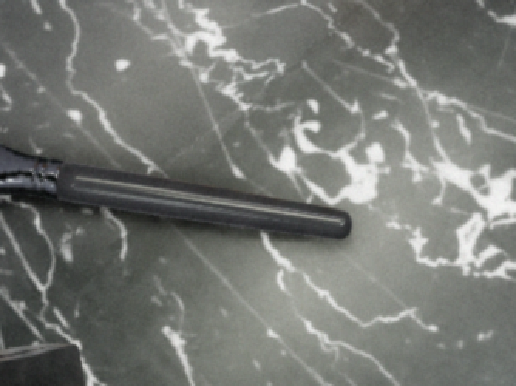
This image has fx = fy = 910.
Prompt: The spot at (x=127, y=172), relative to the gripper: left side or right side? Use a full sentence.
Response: Relative to the gripper, the spot at (x=127, y=172) is on the left.

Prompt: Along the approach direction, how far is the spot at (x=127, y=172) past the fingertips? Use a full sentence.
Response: Along the gripper's pointing direction, the spot at (x=127, y=172) lies ahead of the fingertips by 19.3 centimetres.

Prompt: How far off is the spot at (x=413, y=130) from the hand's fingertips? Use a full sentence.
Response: Measured at the fingertips, my distance to the spot at (x=413, y=130) is 24.1 centimetres.

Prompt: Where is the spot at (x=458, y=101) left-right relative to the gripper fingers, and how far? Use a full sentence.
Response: To line the gripper up with the spot at (x=458, y=101), it needs to move 5.9 centimetres right.

